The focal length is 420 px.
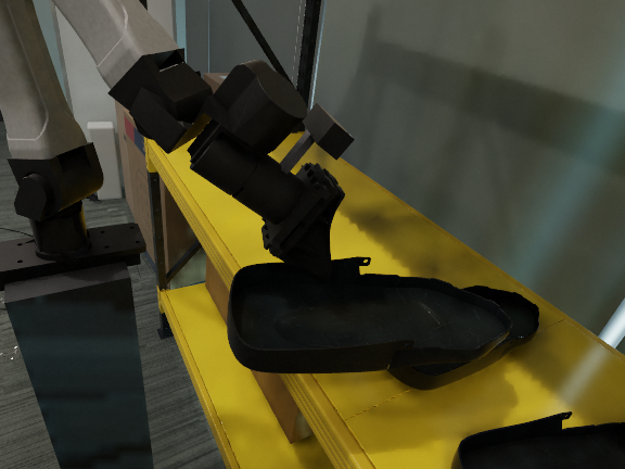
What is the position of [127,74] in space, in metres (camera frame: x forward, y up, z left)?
(0.366, 0.142, 0.164)

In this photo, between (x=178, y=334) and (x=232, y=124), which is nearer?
(x=232, y=124)

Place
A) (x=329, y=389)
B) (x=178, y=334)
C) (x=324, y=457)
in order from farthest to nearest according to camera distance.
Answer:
(x=178, y=334)
(x=324, y=457)
(x=329, y=389)

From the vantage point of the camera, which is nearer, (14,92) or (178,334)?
(14,92)

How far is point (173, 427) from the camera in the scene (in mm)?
1248

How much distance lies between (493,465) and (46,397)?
0.589 meters

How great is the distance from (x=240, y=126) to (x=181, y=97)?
0.066m

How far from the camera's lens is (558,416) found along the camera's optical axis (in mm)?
477

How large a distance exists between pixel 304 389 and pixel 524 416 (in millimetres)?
282

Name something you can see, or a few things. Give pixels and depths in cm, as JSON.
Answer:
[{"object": "black plastic housing", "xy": [348, 321], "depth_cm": 47.2}]

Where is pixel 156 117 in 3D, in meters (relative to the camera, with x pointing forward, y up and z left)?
(0.371, 0.105, 0.140)

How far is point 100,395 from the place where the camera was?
631mm

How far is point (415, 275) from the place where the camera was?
766mm

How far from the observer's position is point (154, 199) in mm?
1229

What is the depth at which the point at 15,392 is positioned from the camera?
1.270m

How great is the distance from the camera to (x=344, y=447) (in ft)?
1.510

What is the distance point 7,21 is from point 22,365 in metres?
1.328

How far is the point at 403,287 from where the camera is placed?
1.721ft
